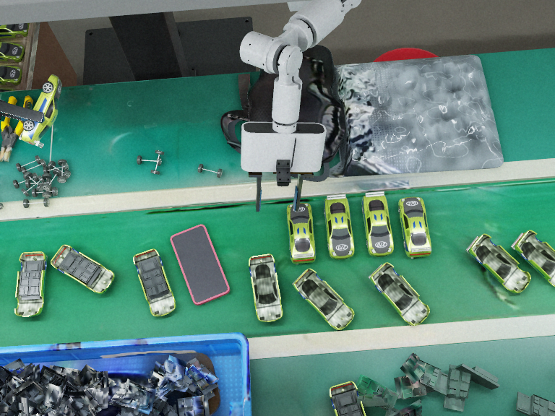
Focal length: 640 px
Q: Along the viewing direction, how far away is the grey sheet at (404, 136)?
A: Around 144 cm.
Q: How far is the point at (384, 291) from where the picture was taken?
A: Around 134 cm.
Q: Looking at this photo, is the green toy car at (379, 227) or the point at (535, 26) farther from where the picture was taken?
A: The point at (535, 26).
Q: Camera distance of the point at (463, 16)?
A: Around 252 cm.
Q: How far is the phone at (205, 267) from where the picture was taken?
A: Around 138 cm.
